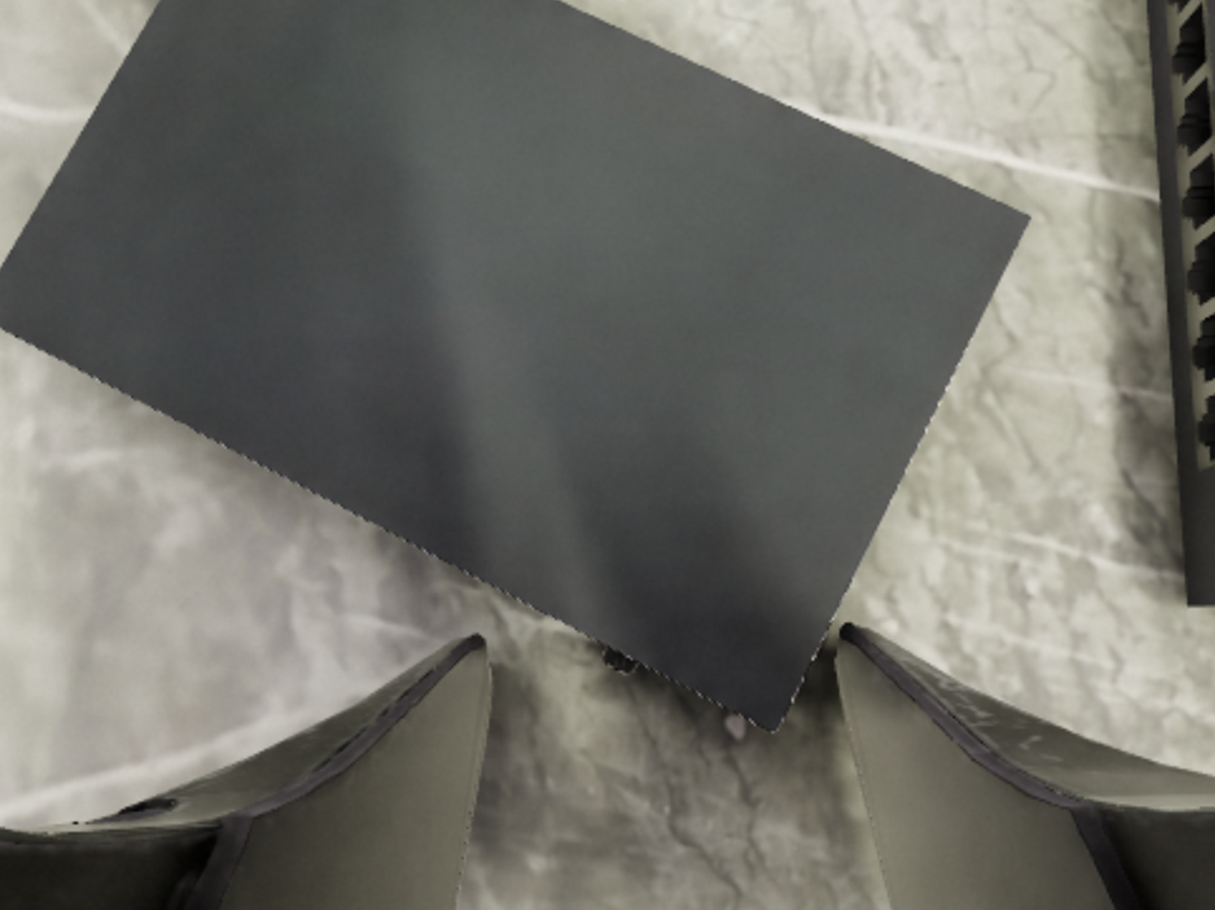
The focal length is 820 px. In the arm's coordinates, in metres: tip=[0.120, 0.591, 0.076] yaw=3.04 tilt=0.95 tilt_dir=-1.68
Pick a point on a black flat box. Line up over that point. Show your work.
Black flat box: pixel (581, 220)
Where the gripper would land: (663, 625)
Gap right in the image ≈ -0.011 m
Gap up in the image ≈ 0.071 m
Image right, in the arm's axes = (cos(yaw), sin(yaw)) = (cos(3.04), sin(3.04)) = (-0.995, 0.101)
Image up, in the arm's axes = (-sin(yaw), cos(yaw)) = (-0.101, -0.995)
Move = gap right · image right + gap up · image up = -0.011 · (-0.995, 0.101) + 0.071 · (-0.101, -0.995) = (0.004, -0.072) m
New position = tip + move = (0.120, 0.591) + (0.004, -0.072) = (0.124, 0.519) m
Length of the move = √(0.004² + (-0.072)²) = 0.072 m
Lined up to begin with (within 0.02 m)? 0.072 ≥ 0.02, so no
